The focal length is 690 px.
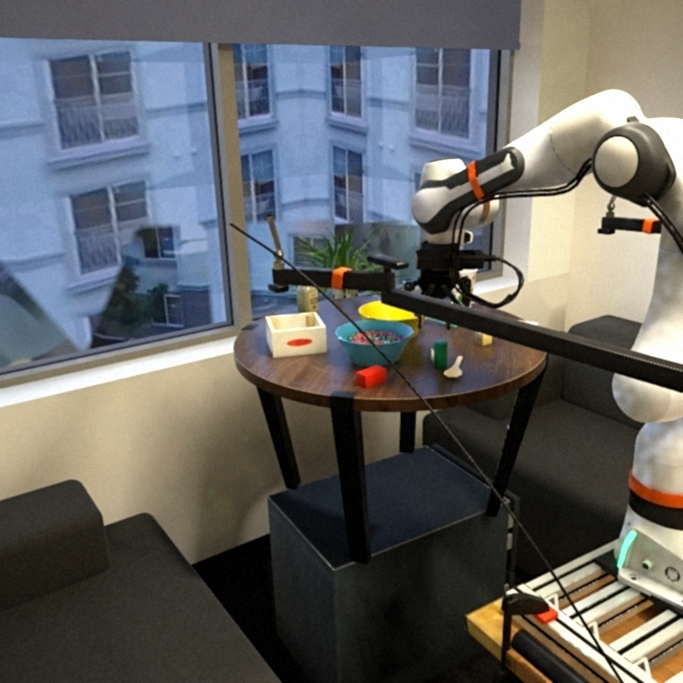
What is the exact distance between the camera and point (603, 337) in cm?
243.0

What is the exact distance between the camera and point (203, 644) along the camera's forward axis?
147.4 cm

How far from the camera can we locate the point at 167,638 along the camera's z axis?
1.49 meters

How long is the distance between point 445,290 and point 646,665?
2.552ft

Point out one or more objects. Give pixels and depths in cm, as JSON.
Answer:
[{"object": "red rectangular block", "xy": [379, 375], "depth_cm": 143.5}, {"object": "potted green plant", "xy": [337, 258], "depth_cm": 233.9}, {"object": "white box", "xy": [309, 338], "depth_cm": 161.0}]

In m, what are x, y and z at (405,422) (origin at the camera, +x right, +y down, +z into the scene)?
(0.195, 0.250, 2.109)

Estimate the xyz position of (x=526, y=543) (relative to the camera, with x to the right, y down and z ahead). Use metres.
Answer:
(0.592, 0.649, 2.203)

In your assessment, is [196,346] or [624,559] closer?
[624,559]

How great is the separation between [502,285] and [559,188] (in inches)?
72.56

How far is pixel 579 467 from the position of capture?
2133mm

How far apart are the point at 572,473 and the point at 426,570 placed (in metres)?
0.62

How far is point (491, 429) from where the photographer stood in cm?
239.5

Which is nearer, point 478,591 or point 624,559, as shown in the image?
point 624,559

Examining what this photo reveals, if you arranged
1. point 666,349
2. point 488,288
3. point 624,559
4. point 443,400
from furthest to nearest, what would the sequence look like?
point 488,288 → point 443,400 → point 624,559 → point 666,349

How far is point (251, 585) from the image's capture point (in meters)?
2.29

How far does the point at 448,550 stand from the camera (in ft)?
5.85

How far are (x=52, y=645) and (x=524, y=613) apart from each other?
1.04 meters

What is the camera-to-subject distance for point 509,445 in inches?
67.19
